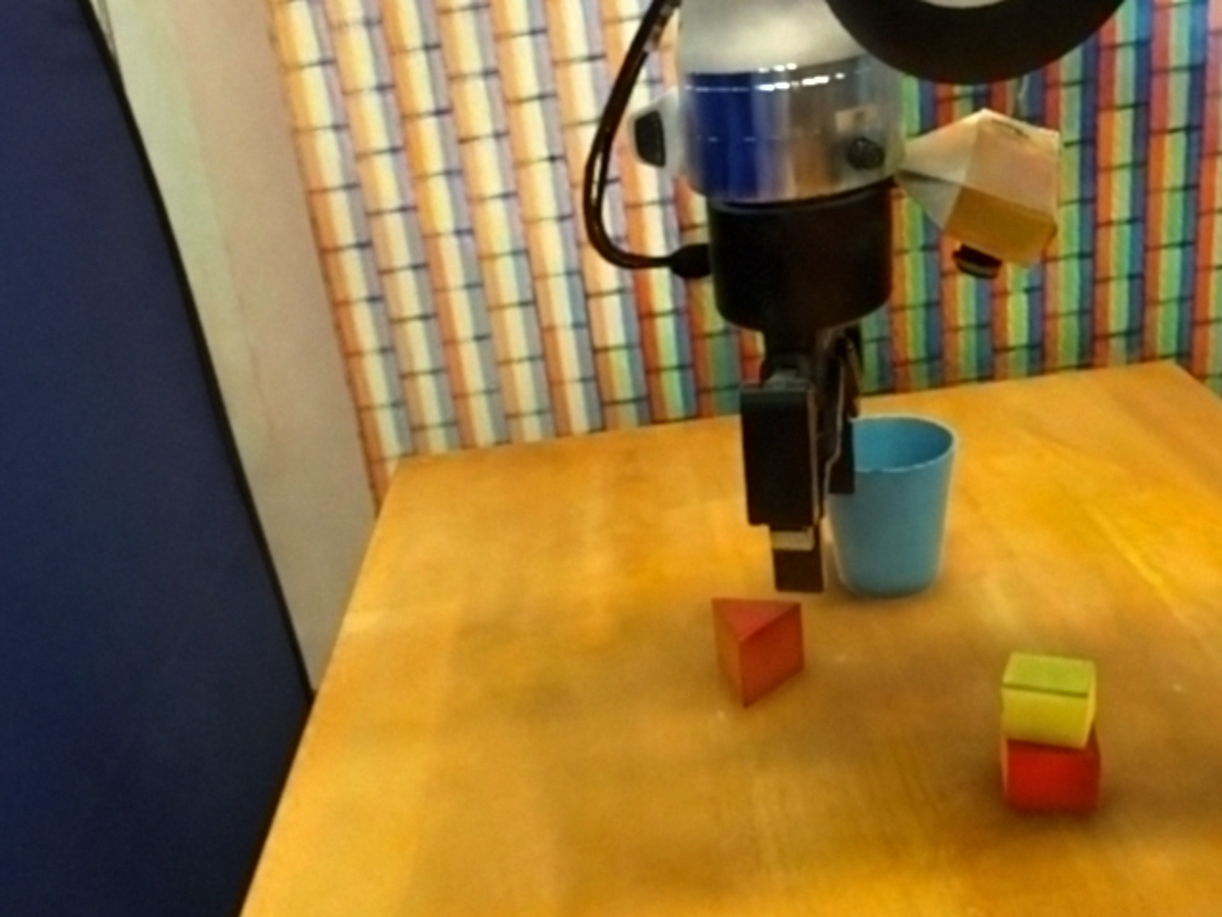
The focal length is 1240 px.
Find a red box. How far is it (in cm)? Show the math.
Location: (1053, 775)
Edges: (1001, 761), (1100, 761)
Size in the image = 1100 - 1001 = 99 px
True size ~ 4.0 cm
Depth = focal length * true size / size in the image = 1240 * 4.0 / 99 = 50.1 cm
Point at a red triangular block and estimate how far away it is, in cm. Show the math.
Location: (765, 633)
Edges: (755, 599), (764, 695)
Size in the image = sqrt((764 - 755)**2 + (695 - 599)**2) = 96 px
True size ~ 4.8 cm
Depth = focal length * true size / size in the image = 1240 * 4.8 / 96 = 62.0 cm
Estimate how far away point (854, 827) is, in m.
0.534
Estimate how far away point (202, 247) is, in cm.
128.8
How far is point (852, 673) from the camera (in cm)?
63.6
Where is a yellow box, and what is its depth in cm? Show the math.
Location: (1030, 702)
Edges: (1001, 695), (1095, 705)
Size in the image = sqrt((1095 - 1001)**2 + (705 - 695)**2) = 95 px
True size ~ 4.0 cm
Depth = focal length * true size / size in the image = 1240 * 4.0 / 95 = 52.2 cm
